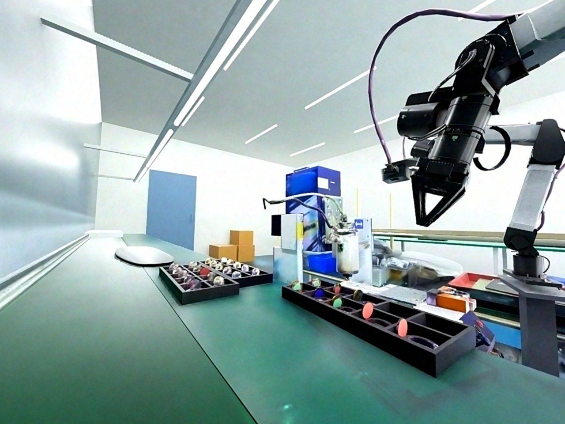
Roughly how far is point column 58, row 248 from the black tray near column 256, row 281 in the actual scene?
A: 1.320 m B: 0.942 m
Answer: A
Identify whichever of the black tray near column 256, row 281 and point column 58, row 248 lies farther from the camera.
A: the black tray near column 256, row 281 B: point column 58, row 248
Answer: B
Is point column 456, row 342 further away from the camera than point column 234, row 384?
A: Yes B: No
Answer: A
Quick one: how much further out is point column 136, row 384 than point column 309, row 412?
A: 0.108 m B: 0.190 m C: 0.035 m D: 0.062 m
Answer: C
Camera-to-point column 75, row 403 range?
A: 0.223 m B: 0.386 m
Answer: A
